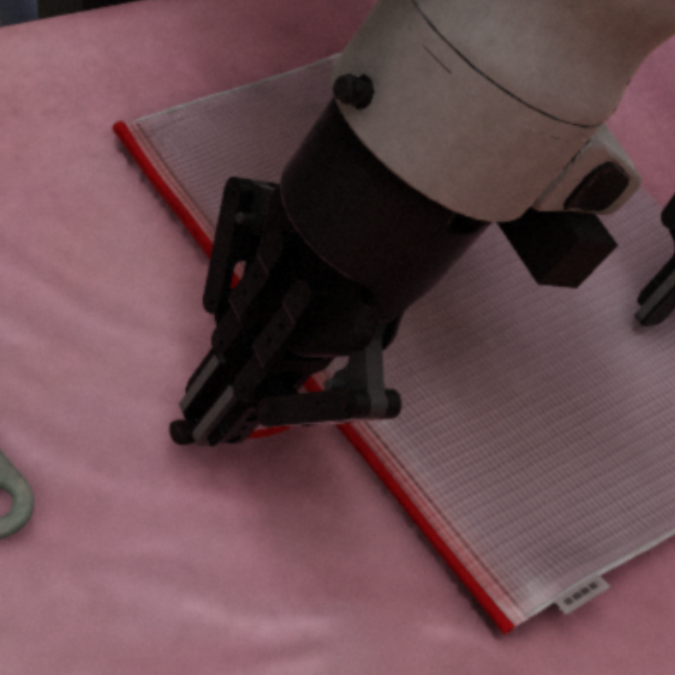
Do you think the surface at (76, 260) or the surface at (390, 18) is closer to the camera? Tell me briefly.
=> Going with the surface at (390, 18).
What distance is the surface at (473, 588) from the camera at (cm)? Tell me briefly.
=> About 53.1 centimeters from the camera.
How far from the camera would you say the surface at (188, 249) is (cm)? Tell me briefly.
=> 63.1 centimeters, roughly.
